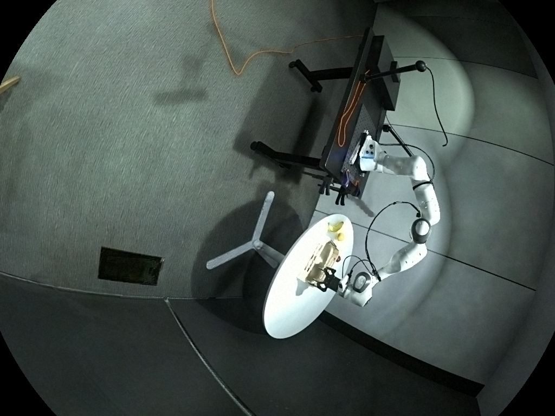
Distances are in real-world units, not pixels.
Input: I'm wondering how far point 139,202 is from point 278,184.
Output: ~119.8 cm.
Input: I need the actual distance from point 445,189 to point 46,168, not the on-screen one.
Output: ~299.3 cm.
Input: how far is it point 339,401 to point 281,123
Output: ~215.2 cm.
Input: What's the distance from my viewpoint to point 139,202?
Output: ~110.7 cm.
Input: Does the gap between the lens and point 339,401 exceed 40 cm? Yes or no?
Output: Yes.
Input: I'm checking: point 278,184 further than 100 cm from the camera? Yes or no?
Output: Yes.
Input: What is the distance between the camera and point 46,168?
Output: ~61.9 cm.
